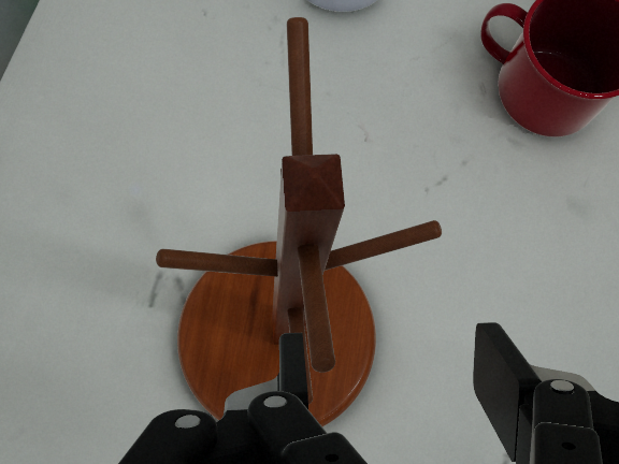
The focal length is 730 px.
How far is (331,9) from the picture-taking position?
0.641 m

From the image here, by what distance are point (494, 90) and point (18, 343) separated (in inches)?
17.33

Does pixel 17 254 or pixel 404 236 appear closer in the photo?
pixel 404 236

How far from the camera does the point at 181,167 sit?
598 mm

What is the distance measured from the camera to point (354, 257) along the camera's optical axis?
36.0cm

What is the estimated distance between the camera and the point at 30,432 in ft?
1.746

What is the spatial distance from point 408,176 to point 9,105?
33.3 centimetres

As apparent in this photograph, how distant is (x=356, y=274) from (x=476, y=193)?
0.125m

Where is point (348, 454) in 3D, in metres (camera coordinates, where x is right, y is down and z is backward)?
(0.007, 0.040, -0.131)

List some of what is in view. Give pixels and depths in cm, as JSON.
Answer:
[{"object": "brown wooden mug tree", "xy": [342, 343], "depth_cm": 54.5}, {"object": "red mug", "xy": [544, 99], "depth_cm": 57.2}]

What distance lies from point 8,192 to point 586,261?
46.9cm

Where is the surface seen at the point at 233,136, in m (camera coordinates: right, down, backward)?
(-0.063, -0.079, -0.608)

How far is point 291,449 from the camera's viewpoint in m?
0.134

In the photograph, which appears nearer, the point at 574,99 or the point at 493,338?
the point at 493,338

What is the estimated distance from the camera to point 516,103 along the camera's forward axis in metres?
0.605

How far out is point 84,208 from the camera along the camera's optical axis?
1.912 ft

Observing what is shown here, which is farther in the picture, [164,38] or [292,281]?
[164,38]

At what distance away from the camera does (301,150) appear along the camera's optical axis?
11.74 inches
